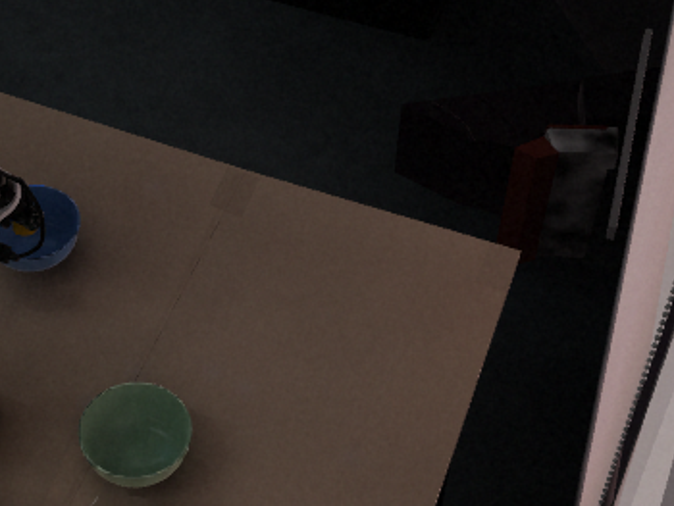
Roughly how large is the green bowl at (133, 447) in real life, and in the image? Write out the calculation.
True span ≈ 13.3 cm
Edge pixels: (77, 434), (192, 434)
Span in the image = 192 - 77 = 115 px
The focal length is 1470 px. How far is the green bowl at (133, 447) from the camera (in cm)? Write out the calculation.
Depth = focal length · true span / span in the image = 1470 · 13.3 / 115 = 170.0 cm
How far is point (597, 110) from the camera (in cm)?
283.7
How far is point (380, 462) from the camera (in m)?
1.72
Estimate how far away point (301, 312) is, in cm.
187.5
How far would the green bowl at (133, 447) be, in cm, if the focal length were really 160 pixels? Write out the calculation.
Depth = focal length · true span / span in the image = 160 · 13.3 / 115 = 18.5 cm
